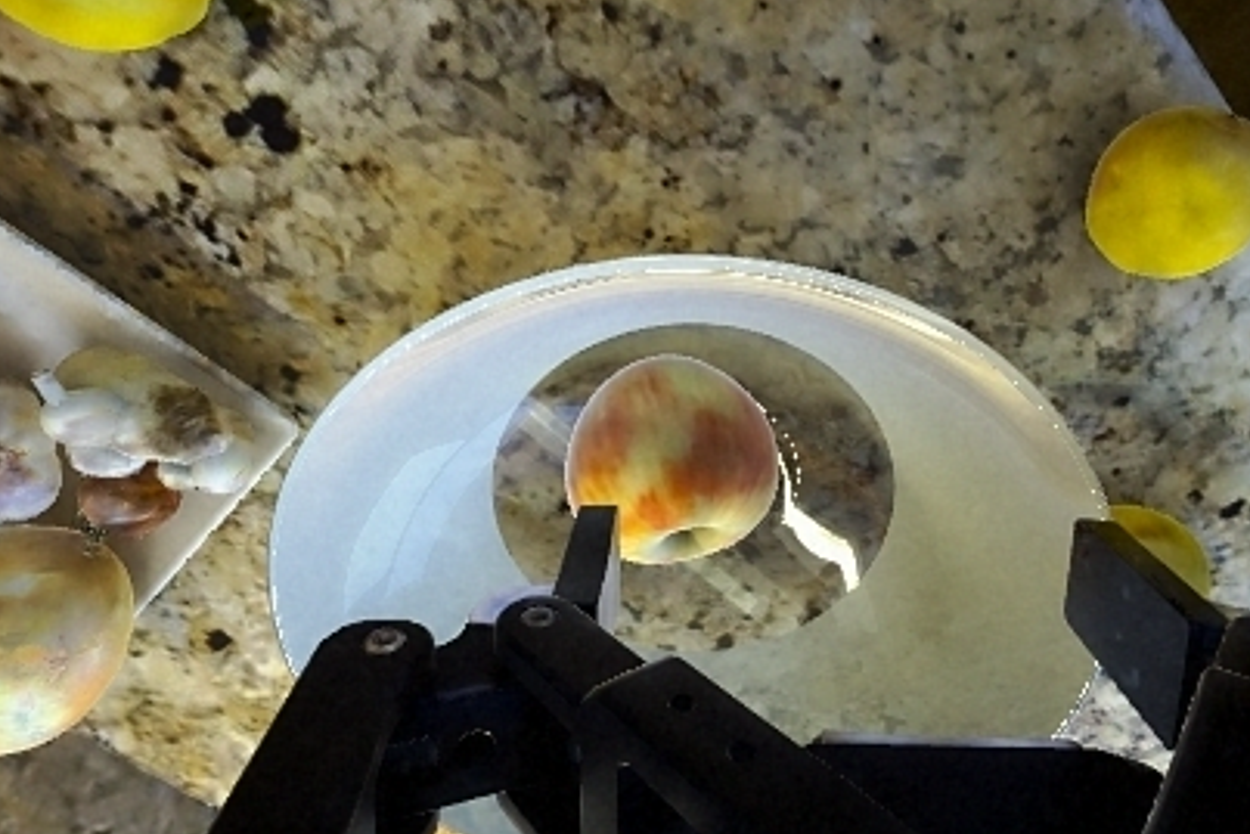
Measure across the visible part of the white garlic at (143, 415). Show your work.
Physical size ≈ 4.5 cm
Edge pixels: (132, 474), (153, 362)
Size in pixels = √((153 - 132)² + (474 - 362)²) = 114 px
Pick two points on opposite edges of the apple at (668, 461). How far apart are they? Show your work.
Physical size ≈ 7.8 cm
Edge pixels: (597, 390), (742, 536)
Size in pixels = √((742 - 597)² + (536 - 390)²) = 206 px
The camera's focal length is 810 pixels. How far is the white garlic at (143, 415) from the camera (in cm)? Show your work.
Depth = focal length × physical size / size in pixels = 810 × 4.5 / 114 = 32.0 cm
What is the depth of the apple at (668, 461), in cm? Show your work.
Depth = focal length × physical size / size in pixels = 810 × 7.8 / 206 = 30.7 cm
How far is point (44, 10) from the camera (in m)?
0.24
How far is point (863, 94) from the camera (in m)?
0.30
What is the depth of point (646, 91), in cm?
30.4
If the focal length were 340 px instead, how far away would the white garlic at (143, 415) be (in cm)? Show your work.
Depth = focal length × physical size / size in pixels = 340 × 4.5 / 114 = 13.4 cm
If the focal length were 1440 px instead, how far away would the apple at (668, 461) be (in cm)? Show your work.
Depth = focal length × physical size / size in pixels = 1440 × 7.8 / 206 = 54.5 cm
